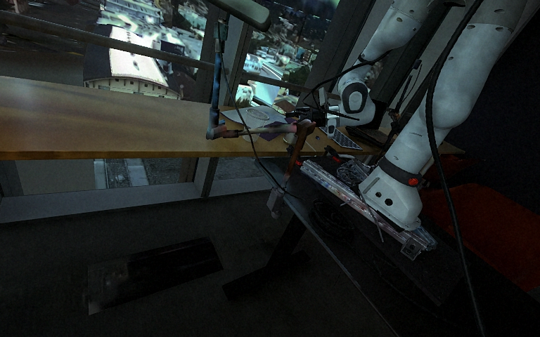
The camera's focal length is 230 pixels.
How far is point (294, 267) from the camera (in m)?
1.380
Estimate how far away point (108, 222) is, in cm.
124.6
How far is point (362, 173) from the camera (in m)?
0.960
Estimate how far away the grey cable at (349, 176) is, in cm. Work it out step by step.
True size ≈ 10.2 cm
Endpoints: (338, 167), (357, 182)
Apparent size = √((357 - 338)² + (182 - 167)²) = 24 px
Distance from the camera = focal length · true size / apparent size = 230 · 10.2 / 24 = 97.8 cm
